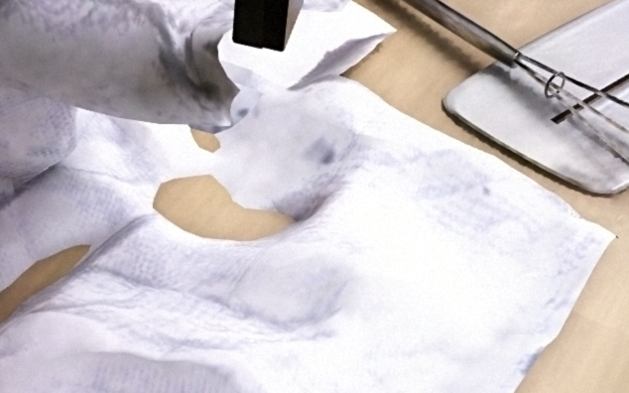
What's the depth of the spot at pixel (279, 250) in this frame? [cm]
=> approx. 37.8 cm
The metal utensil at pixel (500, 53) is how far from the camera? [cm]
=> approx. 45.5 cm
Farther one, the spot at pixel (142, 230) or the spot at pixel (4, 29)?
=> the spot at pixel (142, 230)
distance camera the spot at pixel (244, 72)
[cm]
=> approx. 44.0 cm
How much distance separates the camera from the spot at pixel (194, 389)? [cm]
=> approx. 35.2 cm
